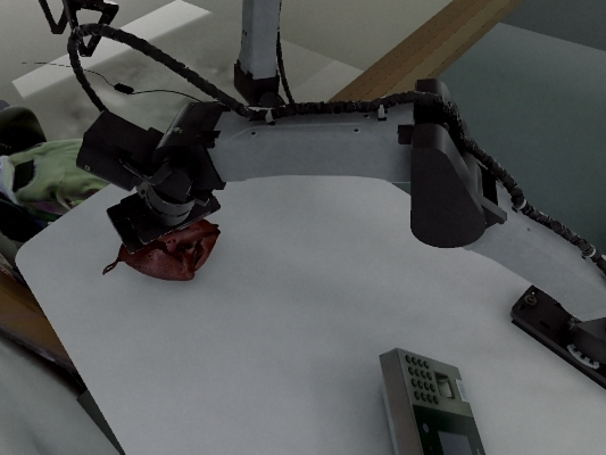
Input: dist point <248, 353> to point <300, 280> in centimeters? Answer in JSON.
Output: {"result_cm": 14.2}
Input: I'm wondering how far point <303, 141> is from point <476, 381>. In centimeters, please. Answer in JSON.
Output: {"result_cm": 41.7}
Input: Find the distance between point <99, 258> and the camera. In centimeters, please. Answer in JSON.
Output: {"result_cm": 73.6}
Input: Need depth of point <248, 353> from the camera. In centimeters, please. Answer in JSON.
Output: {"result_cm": 61.1}
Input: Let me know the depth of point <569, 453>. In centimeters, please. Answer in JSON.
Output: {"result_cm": 50.8}
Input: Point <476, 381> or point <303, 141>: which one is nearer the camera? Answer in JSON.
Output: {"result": "point <303, 141>"}
